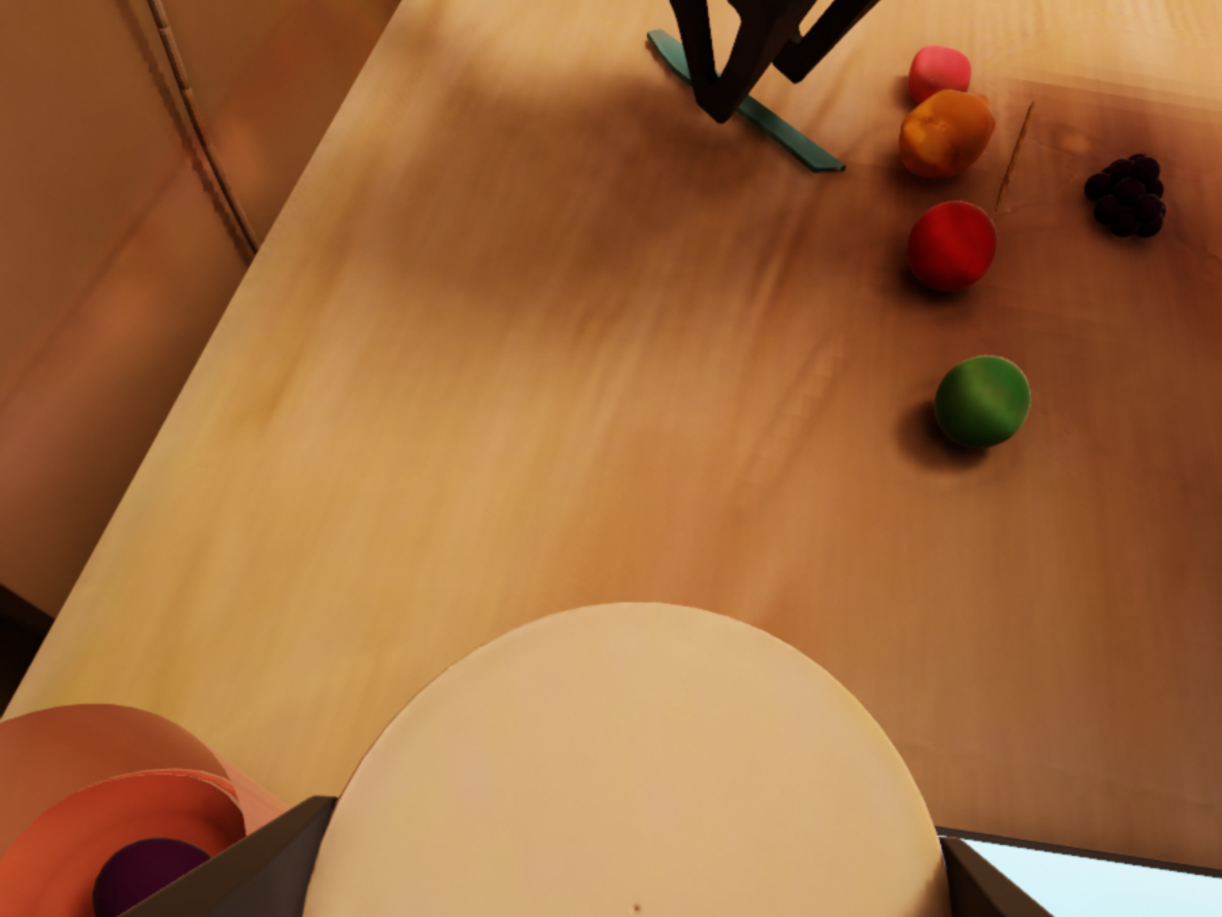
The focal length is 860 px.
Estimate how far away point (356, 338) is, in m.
0.277
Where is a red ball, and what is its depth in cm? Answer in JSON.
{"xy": [967, 251], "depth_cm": 28.4}
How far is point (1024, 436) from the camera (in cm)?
27.9
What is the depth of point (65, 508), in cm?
51.8
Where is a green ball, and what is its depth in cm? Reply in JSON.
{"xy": [979, 399], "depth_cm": 25.3}
